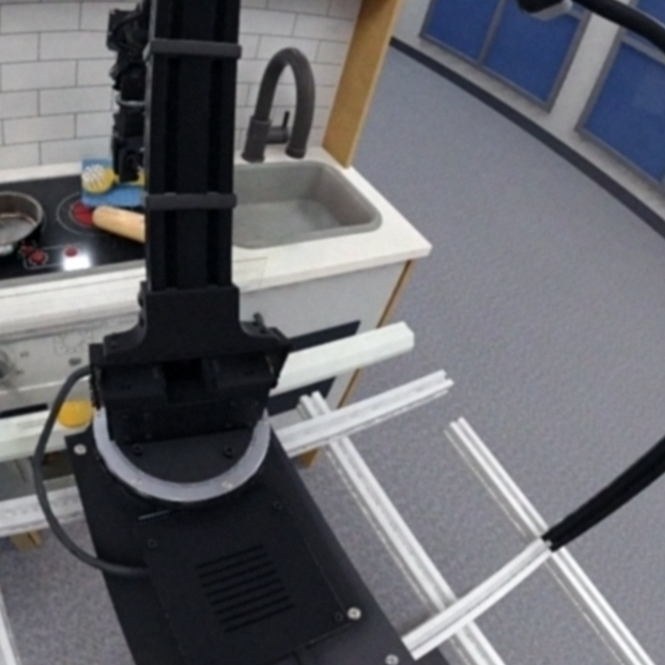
depth separation pixel (29, 3) to pixel (608, 405) = 1115 mm
the bread at (132, 226) distance from lens = 489 mm
far object pixel (397, 467) vs the silver pot at (5, 228) = pixel (397, 467)
measured depth of pixel (623, 438) = 1424 mm
nearest to cam (pixel (138, 246)|pixel (170, 183)) = pixel (170, 183)
